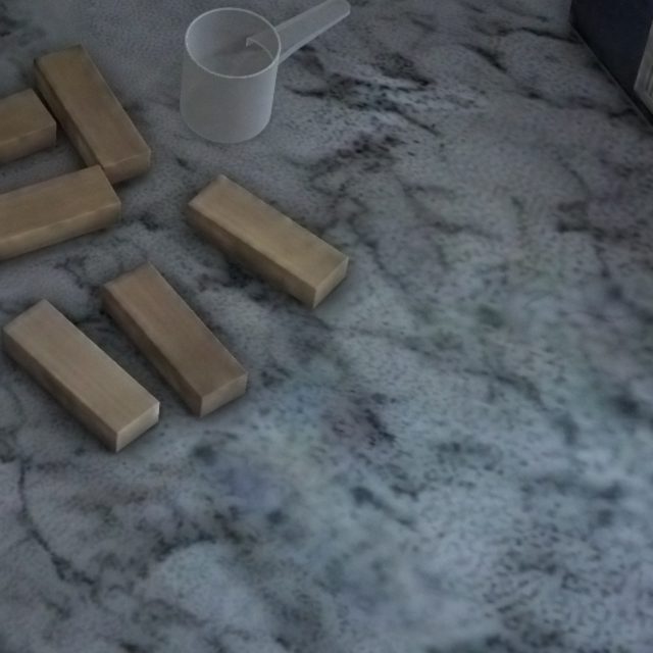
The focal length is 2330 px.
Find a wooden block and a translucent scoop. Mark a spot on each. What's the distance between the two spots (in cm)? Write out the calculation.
Wooden block: at (103, 394), depth ≈ 100.2 cm
Translucent scoop: at (235, 86), depth ≈ 108.0 cm
Gap across the image ≈ 15.0 cm
Depth gap = 108.0 - 100.2 = 7.8 cm
Total distance = √(gap across the image² + depth gap²) = √(15.0² + 7.8²) = 16.9 cm
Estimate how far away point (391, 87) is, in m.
1.150
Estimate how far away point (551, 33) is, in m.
1.185
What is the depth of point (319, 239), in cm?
106.7
